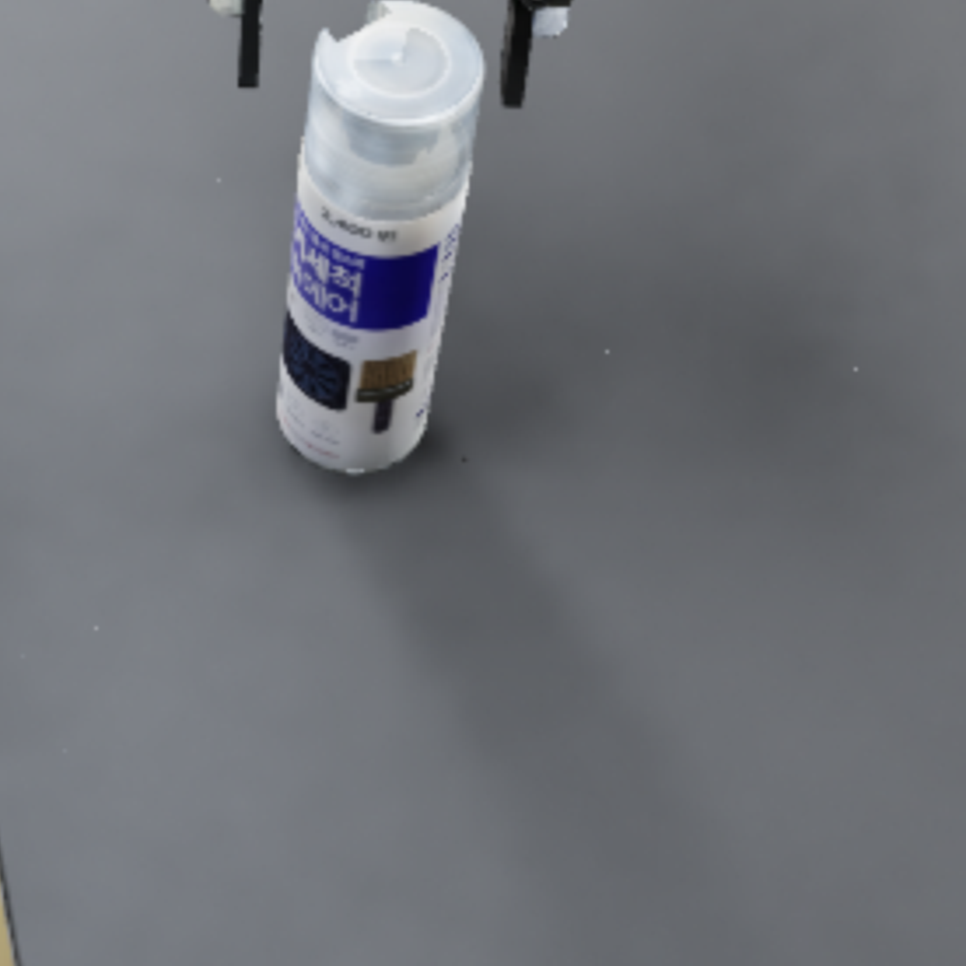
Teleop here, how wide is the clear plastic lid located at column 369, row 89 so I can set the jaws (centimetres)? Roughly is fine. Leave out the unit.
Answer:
6
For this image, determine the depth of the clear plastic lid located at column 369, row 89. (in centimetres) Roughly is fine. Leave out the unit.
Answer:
83
